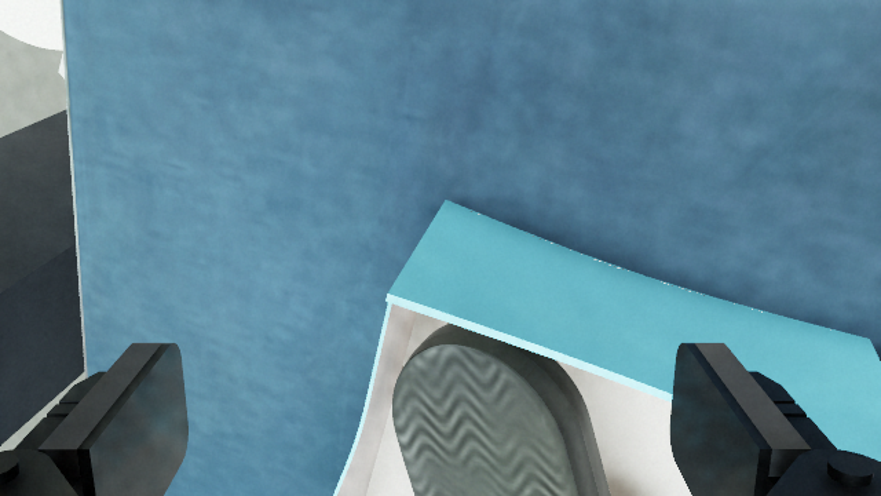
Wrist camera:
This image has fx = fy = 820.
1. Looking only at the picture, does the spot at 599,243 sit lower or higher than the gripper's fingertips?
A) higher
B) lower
A
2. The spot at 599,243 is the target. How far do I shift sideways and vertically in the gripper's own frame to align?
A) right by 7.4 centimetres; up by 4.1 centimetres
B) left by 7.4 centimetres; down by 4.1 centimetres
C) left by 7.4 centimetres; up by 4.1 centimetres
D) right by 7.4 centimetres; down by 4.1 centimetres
D
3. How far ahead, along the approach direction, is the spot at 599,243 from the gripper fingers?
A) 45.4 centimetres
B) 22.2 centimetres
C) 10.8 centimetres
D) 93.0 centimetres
B
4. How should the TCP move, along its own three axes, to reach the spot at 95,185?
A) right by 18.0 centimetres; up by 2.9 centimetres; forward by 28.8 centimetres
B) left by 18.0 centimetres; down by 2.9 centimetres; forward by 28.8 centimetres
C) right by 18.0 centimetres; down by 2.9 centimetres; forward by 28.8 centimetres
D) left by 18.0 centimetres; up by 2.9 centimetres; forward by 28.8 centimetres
B
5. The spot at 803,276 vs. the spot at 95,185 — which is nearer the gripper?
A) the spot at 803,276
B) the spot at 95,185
A
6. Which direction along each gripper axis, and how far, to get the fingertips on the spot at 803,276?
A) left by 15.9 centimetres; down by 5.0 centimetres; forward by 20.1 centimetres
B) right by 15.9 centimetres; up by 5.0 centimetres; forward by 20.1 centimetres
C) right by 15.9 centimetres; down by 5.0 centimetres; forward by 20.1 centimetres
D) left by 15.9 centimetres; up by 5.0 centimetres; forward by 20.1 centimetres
C
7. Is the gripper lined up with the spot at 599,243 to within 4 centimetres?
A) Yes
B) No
B
